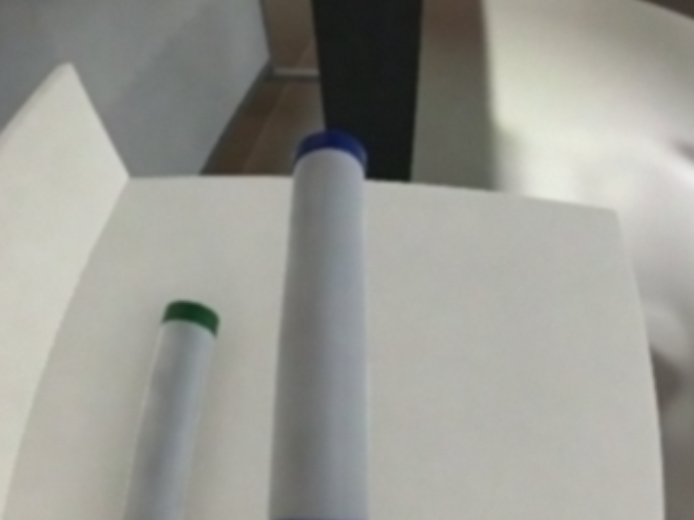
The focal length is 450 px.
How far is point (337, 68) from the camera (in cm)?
56.5
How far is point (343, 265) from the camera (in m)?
0.087
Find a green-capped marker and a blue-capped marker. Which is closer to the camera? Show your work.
Green-capped marker: pixel (176, 346), depth ≈ 13.0 cm
Blue-capped marker: pixel (311, 362), depth ≈ 7.6 cm
Comparison: 7.6 < 13.0
Answer: blue-capped marker
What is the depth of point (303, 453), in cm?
6.9
